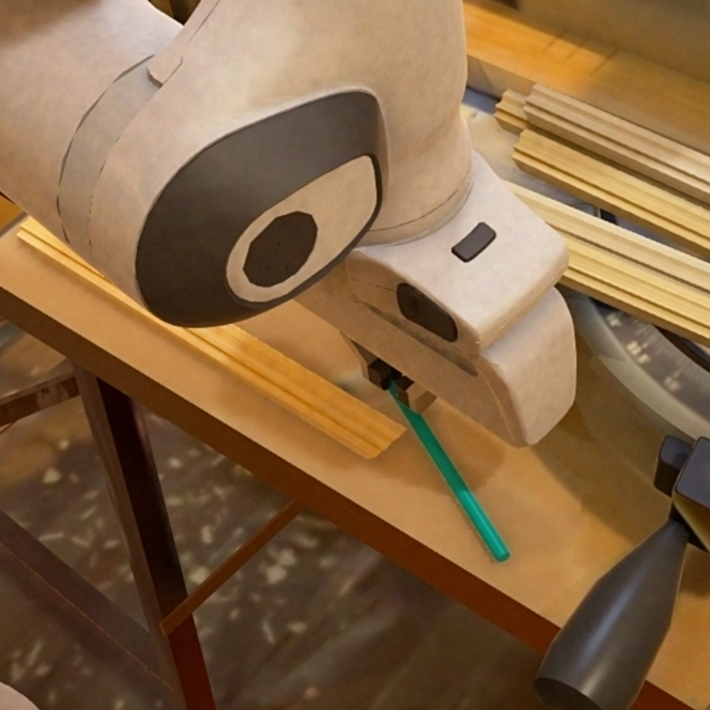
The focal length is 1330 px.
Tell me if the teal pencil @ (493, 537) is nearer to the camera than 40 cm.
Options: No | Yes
No
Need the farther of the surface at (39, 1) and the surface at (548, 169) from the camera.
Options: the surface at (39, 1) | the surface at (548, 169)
the surface at (548, 169)
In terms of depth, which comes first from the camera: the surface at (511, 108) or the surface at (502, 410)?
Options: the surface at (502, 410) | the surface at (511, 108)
the surface at (502, 410)
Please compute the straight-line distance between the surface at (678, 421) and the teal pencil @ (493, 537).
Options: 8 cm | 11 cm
11 cm
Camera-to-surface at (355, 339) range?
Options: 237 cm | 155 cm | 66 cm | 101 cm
66 cm
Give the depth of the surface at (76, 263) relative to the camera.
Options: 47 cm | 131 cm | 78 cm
78 cm
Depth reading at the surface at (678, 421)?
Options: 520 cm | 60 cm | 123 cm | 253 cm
60 cm
